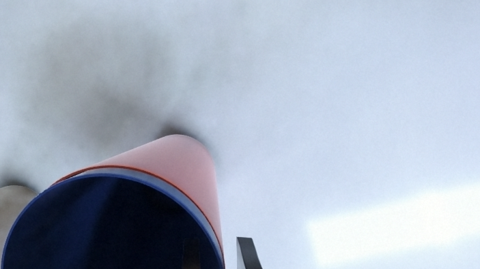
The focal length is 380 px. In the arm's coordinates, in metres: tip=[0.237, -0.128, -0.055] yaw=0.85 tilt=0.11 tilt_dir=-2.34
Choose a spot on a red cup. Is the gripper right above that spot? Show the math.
Red cup: at (182, 160)
Spot straight below the gripper: (220, 258)
Error right in the picture ≈ -0.023 m
Error up in the picture ≈ 0.034 m
Picture right, in the arm's axes = (cos(yaw), sin(yaw)) = (cos(0.85), sin(0.85)) = (0.660, 0.751)
Picture up, in the arm's axes = (-sin(yaw), cos(yaw)) = (-0.751, 0.660)
Move = error right × picture right + error up × picture up = -0.023 × (0.660, 0.751) + 0.034 × (-0.751, 0.660) = (-0.041, 0.005) m
Goal = tip + move = (0.237, -0.128) + (-0.041, 0.005) = (0.196, -0.123) m
Length of the move = √((-0.041)² + 0.005²) = 0.041 m
Lined up (within 0.02 m)? 0.041 ≥ 0.02, so no
